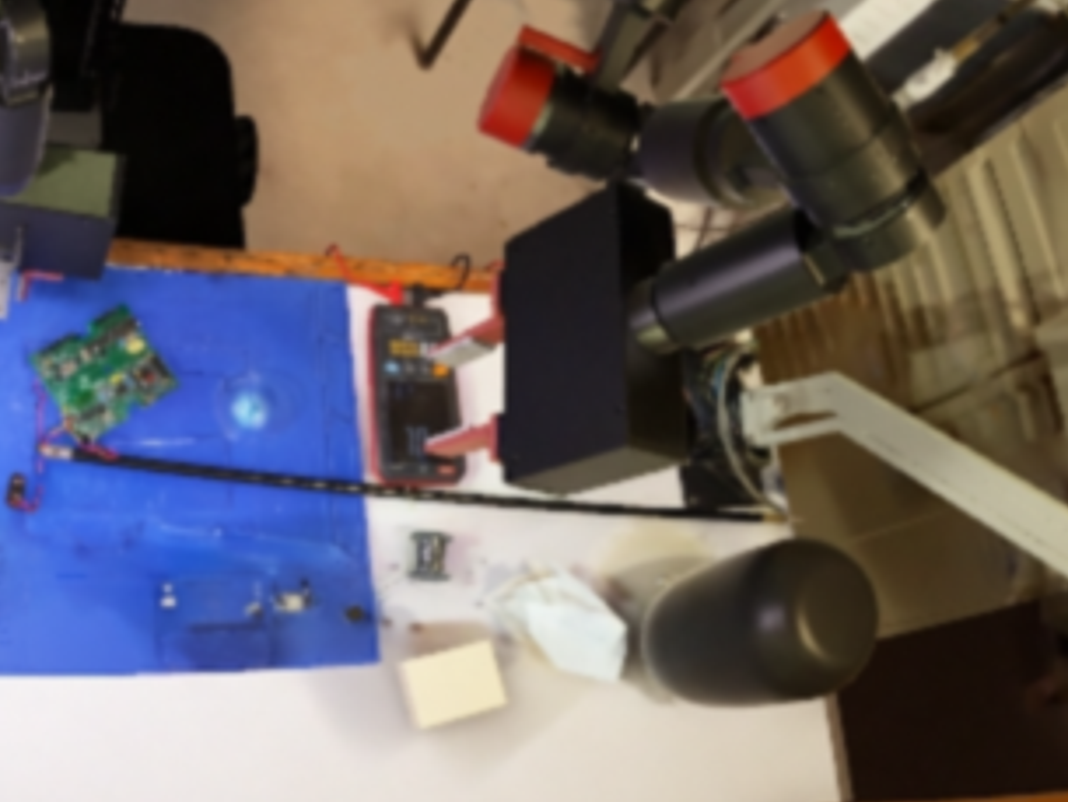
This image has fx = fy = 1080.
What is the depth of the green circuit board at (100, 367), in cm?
77.5
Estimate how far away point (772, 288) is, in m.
0.451
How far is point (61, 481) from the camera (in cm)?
69.5
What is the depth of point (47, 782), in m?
0.609
